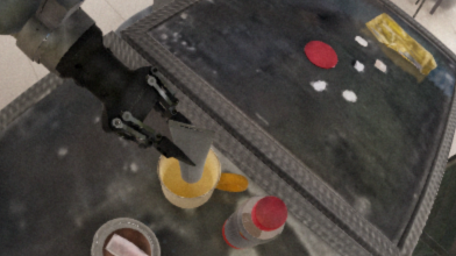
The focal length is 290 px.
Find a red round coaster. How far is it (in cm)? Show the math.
Location: (319, 49)
Edges: (304, 46), (337, 62)
Span in the image = √((337 - 304)² + (62 - 46)²) = 37 px
Physical span ≈ 9.1 cm
Distance from the camera = focal length × physical span / span in the image = 290 × 9.1 / 37 = 71.3 cm
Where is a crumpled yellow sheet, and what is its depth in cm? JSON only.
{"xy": [408, 49], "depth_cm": 73.2}
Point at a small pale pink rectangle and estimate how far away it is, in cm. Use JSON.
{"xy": [118, 246], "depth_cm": 39.8}
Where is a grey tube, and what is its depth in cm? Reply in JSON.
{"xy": [191, 146], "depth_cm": 33.4}
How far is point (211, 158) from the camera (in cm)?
45.0
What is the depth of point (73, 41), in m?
0.260
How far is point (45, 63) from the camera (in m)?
0.266
